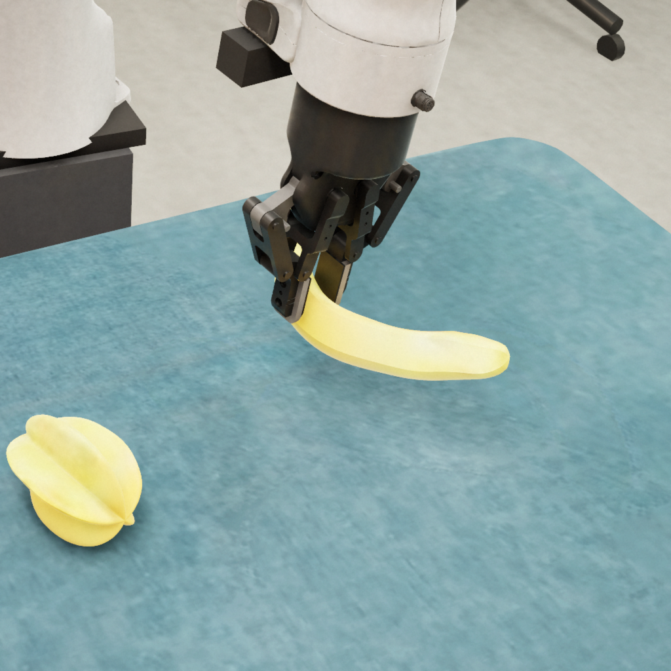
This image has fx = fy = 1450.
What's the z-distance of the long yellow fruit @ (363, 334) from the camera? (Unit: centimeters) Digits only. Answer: 93.8
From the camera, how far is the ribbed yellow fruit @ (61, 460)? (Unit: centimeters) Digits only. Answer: 85.8
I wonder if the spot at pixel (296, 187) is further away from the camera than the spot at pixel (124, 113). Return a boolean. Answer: False
